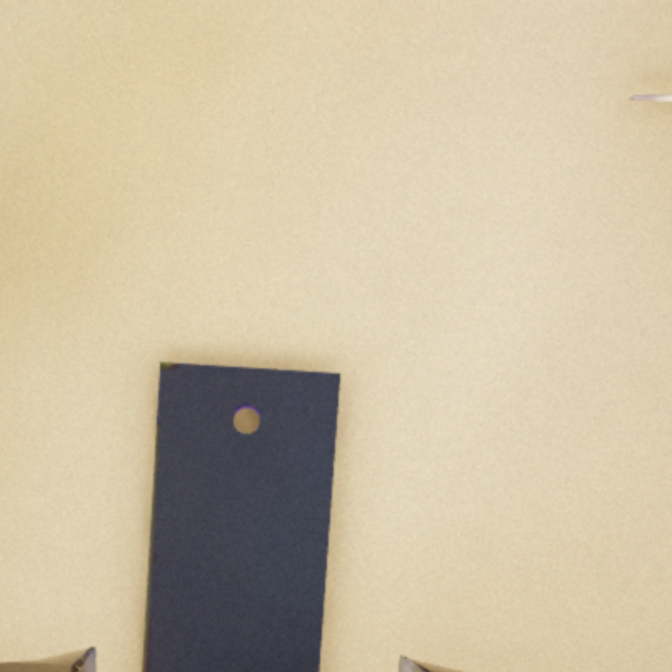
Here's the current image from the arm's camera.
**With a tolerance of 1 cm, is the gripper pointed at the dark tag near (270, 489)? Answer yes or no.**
no

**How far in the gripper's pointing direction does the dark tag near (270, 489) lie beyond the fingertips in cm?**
approx. 2.8 cm

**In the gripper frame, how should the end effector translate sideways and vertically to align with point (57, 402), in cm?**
left 3.3 cm, up 3.8 cm

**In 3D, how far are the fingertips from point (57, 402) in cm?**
approx. 5.9 cm

